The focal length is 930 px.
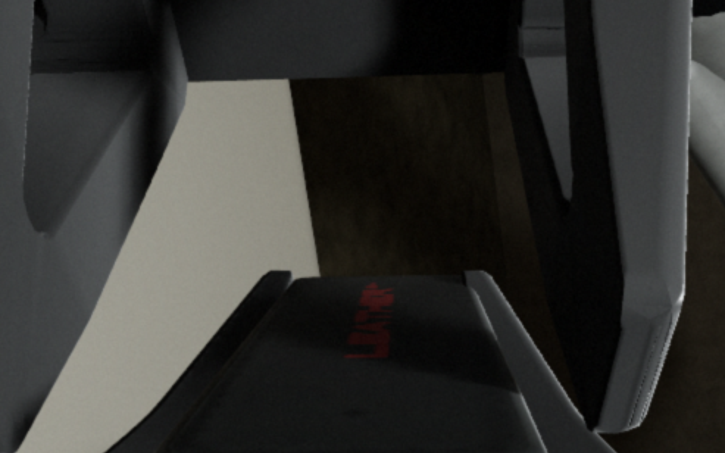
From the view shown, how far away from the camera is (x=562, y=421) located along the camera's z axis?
7.5 centimetres

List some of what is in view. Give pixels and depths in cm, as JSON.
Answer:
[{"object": "leather tag", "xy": [330, 414], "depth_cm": 5.5}]

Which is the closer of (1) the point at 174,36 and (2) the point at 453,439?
(2) the point at 453,439

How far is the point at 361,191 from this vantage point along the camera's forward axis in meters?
2.06

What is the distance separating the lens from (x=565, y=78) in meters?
0.10

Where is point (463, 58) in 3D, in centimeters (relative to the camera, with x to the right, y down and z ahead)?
(1.4, -2.3, 12.7)

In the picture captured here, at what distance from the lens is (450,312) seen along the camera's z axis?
0.285 feet

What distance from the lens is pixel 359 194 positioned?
6.728 feet

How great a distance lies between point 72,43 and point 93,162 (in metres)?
0.03

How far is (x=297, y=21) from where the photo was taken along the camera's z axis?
4.84 inches

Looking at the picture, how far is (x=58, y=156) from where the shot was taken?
3.20 inches

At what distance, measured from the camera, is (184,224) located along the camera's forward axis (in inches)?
21.65

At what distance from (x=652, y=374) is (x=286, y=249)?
59.6 centimetres

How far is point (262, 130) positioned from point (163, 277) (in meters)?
0.15

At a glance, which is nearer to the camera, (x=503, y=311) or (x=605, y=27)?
(x=605, y=27)

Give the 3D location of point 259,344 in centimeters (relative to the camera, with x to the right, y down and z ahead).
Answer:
(-0.8, 1.0, 7.5)

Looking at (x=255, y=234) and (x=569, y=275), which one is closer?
(x=569, y=275)
